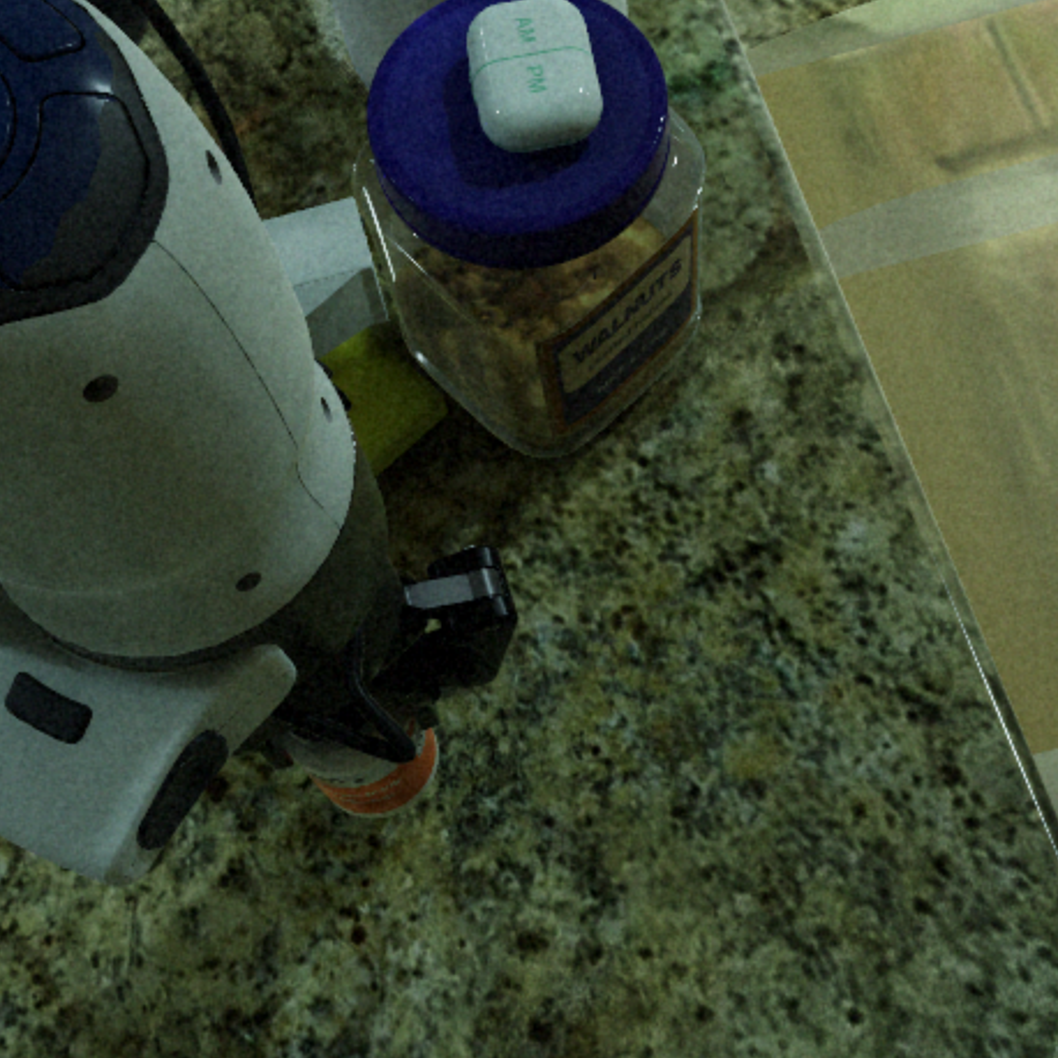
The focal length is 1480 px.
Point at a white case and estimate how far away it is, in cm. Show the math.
Position in the image: (548, 82)
Opposite edges: (471, 86), (593, 62)
Apparent span = √((593 - 471)² + (86 - 62)²) = 124 px
Physical span ≈ 4.5 cm
Distance from the camera = focal length · physical span / apparent span = 1480 · 4.5 / 124 = 53.7 cm
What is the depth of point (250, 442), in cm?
27.7
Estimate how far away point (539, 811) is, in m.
0.640
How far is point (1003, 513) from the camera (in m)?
0.775
